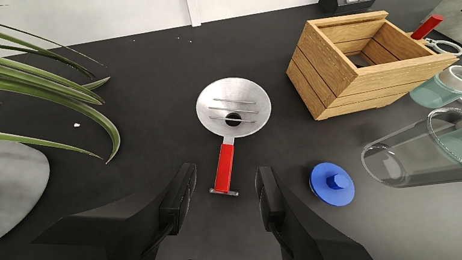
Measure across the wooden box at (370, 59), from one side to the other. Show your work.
True size ≈ 16.5 cm
Edge pixels: (361, 13), (381, 107)
Size in pixels = sqrt((381 - 361)^2 + (107 - 13)^2) = 96 px
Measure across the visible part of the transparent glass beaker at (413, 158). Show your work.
True size ≈ 7.7 cm
Edge pixels: (410, 124), (417, 186)
Size in pixels = sqrt((417 - 410)^2 + (186 - 124)^2) = 62 px
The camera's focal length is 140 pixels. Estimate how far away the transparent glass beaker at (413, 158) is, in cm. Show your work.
Depth = focal length * true size / size in pixels = 140 * 7.7 / 62 = 17.4 cm
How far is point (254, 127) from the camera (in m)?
0.21
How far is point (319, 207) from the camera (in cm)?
19.5
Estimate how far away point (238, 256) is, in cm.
17.1
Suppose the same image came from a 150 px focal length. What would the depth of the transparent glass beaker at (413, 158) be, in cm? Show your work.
Depth = focal length * true size / size in pixels = 150 * 7.7 / 62 = 18.6 cm
